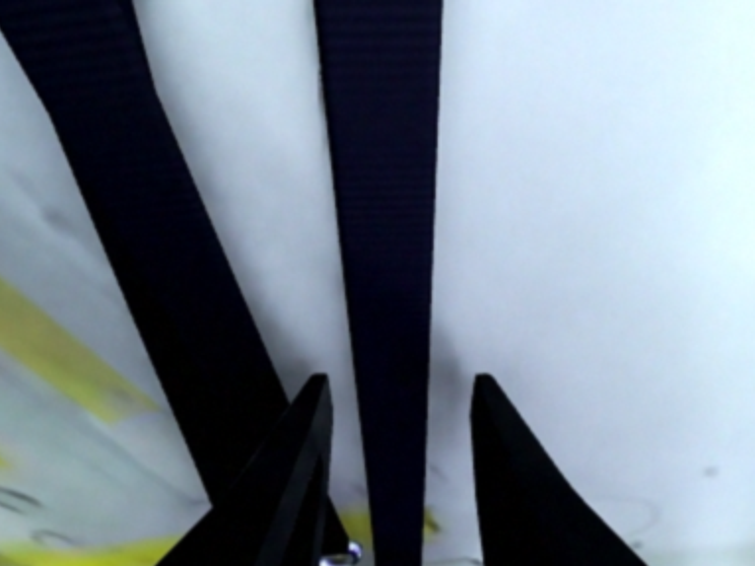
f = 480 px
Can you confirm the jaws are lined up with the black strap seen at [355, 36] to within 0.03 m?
no
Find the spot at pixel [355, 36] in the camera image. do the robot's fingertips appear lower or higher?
lower
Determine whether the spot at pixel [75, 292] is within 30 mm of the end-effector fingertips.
no
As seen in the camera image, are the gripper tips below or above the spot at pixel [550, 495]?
above
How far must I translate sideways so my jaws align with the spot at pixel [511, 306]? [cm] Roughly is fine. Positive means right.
2
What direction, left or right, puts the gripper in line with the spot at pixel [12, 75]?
left
